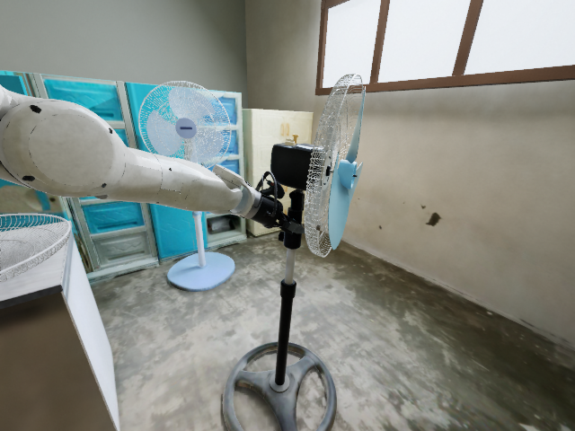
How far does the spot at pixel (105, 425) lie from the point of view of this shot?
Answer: approximately 718 mm
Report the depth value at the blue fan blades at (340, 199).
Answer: approximately 593 mm
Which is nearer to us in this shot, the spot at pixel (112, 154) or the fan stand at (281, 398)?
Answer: the spot at pixel (112, 154)
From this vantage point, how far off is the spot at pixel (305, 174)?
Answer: approximately 610 mm
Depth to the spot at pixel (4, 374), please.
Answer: approximately 531 mm
